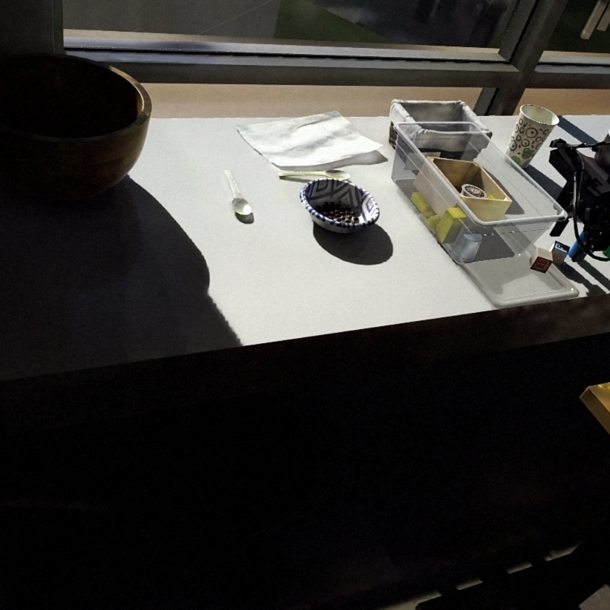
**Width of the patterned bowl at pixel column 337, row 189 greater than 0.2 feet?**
yes

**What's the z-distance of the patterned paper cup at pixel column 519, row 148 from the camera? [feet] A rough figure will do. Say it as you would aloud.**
five feet

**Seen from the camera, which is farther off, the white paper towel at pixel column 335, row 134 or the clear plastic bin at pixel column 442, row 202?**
the white paper towel

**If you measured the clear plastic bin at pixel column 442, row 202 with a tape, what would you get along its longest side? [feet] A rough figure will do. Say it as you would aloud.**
one foot

